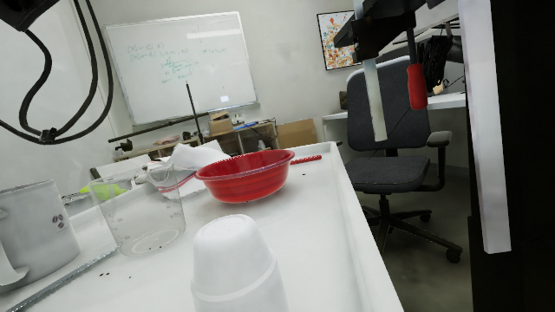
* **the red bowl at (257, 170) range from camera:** 29.2 centimeters
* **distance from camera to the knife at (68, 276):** 21.8 centimeters
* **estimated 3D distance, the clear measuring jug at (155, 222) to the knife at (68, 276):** 9.1 centimeters
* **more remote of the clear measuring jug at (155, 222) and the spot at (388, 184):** The spot at (388, 184)
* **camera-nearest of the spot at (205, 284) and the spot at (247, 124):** The spot at (205, 284)
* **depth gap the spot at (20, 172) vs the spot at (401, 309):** 91.3 centimeters
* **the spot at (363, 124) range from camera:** 147.1 centimeters
